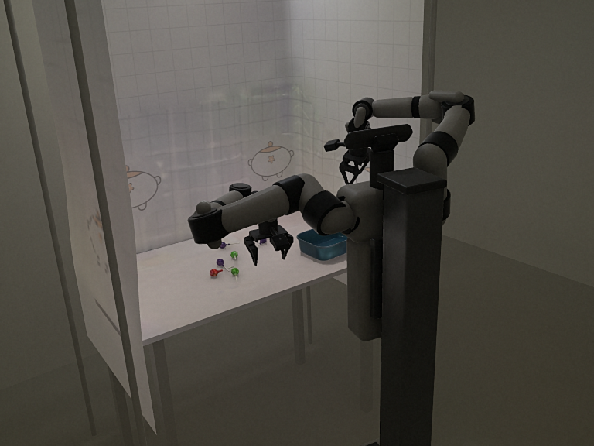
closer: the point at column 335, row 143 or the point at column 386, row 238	the point at column 386, row 238
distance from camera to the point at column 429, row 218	4.4 feet
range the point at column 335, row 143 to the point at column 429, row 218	2.0 feet
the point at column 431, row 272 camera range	4.6 feet
